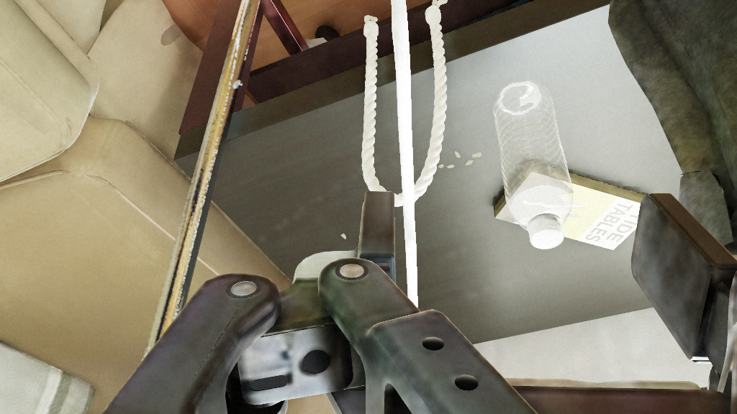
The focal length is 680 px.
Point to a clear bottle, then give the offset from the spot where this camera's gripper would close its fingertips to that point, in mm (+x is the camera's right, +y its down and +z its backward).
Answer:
(536, 136), offset (125, -71, -480)

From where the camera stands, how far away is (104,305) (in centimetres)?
105.4

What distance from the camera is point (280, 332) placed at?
0.375ft

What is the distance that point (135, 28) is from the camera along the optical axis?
1050 millimetres

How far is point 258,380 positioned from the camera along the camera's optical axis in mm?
117

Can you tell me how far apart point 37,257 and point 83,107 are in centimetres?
24.8

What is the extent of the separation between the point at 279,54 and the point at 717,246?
3.856 feet

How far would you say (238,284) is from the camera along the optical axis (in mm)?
116

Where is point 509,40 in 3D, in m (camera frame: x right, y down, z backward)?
(0.141, -0.167, -0.678)

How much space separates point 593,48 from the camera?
68.3 cm

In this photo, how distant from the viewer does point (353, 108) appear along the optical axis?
0.751 m

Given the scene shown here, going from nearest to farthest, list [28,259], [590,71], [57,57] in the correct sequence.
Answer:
[590,71] < [57,57] < [28,259]

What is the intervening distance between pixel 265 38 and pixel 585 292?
2.302 feet

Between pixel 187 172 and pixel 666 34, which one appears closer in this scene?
pixel 666 34

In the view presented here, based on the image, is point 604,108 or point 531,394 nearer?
point 531,394

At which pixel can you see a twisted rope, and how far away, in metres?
[437, 121], 0.657 metres

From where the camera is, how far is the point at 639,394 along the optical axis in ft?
0.310

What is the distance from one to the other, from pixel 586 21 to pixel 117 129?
2.022 ft

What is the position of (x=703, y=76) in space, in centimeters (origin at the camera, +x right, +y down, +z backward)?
(23.7, -9.2, -47.9)
